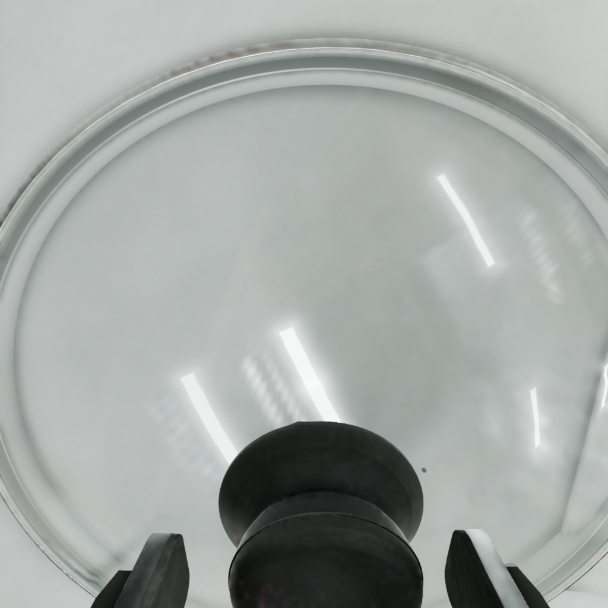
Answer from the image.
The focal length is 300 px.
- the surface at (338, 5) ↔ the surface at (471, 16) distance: 3.6 centimeters
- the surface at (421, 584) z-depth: 6.6 centimeters
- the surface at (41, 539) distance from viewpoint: 12.2 centimeters
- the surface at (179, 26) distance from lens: 8.2 centimeters
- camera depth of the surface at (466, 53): 8.4 centimeters
